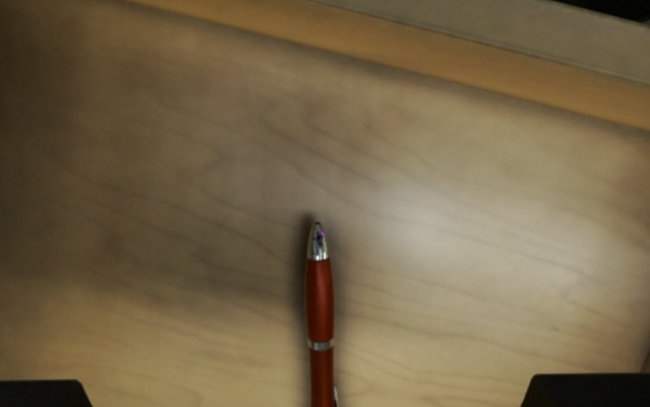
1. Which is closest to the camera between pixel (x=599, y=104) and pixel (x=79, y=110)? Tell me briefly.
Pixel (x=599, y=104) sits closer.
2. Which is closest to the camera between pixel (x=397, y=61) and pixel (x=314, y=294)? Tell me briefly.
Pixel (x=397, y=61) sits closer.
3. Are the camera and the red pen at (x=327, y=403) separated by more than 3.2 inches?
yes
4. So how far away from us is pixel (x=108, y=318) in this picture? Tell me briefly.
Pixel (x=108, y=318) sits about 8.1 inches away.
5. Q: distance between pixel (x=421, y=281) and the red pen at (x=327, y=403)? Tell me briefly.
Around 2.8 inches, point to point.
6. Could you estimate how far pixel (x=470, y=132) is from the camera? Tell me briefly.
About 7.4 inches from the camera.
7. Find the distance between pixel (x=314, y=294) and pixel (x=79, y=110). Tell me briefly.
About 5.1 inches.
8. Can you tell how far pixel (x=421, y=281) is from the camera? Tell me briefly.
Somewhere near 8.0 inches.
